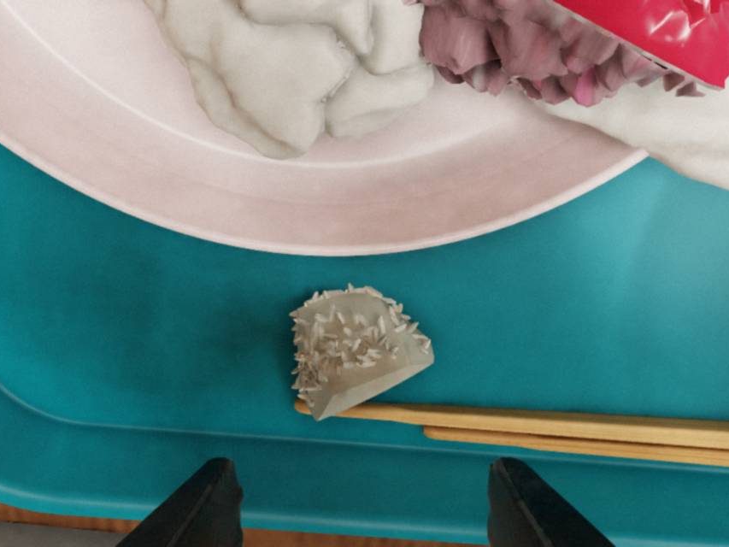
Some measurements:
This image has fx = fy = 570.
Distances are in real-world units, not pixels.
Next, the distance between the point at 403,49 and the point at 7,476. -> The real-world distance between the point at 403,49 and the point at 7,476 is approximately 14.7 cm.
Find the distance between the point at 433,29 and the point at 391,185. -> Taking depth into account, the point at 433,29 and the point at 391,185 are 4.5 cm apart.
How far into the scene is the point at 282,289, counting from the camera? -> In this image, the depth of the point at 282,289 is roughly 14.5 cm.
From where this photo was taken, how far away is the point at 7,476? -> From the lens, the point at 7,476 is about 14.9 cm away.
